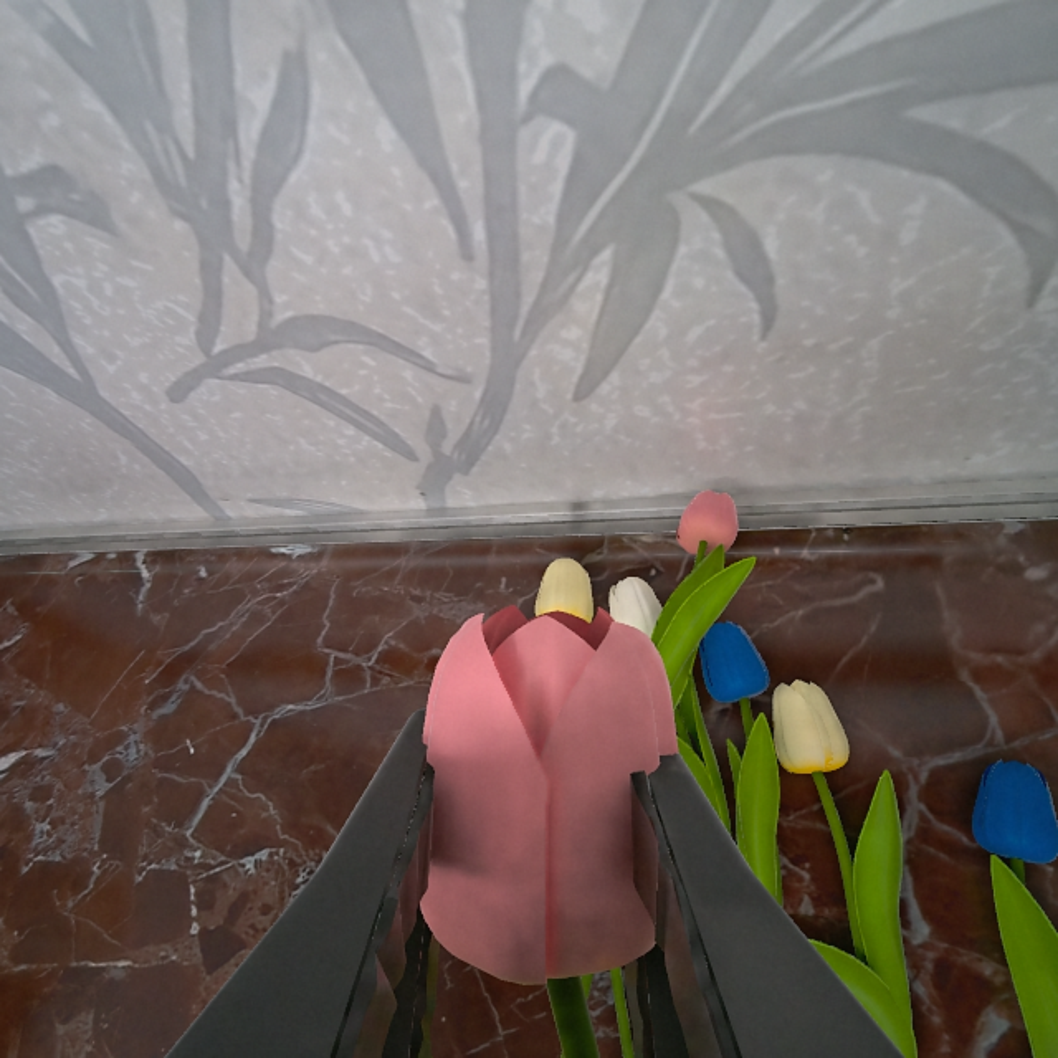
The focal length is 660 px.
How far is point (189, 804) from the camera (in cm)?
43.0
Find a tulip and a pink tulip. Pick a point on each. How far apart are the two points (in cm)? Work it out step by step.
Tulip: at (673, 637), depth ≈ 34.2 cm
Pink tulip: at (509, 781), depth ≈ 7.5 cm
Difference in the image plane ≈ 8.2 cm
Depth difference = 34.2 - 7.5 = 26.7 cm
Distance = √(difference in the image plane² + depth difference²) = √(8.2² + 26.7²) = 27.9 cm
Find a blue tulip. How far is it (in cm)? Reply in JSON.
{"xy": [1007, 829], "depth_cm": 29.9}
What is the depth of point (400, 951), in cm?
6.2
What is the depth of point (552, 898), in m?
0.074
